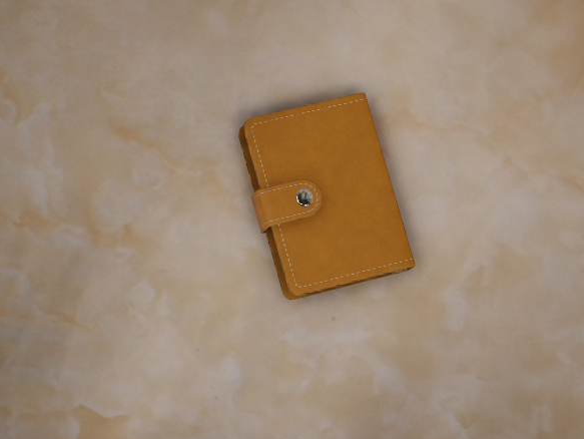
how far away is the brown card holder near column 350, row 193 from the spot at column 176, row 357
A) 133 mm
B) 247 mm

A

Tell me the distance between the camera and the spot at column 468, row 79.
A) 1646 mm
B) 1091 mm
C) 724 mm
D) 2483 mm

B

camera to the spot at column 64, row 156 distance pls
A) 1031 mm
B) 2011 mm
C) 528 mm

A

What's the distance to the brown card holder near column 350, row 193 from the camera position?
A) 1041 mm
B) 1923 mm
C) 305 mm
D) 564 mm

A

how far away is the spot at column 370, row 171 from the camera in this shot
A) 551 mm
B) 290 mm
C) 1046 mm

C

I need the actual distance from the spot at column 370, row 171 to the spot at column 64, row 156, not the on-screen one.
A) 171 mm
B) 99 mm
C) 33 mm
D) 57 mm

A

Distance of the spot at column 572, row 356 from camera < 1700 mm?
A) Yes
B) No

A

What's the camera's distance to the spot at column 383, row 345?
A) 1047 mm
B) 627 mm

A

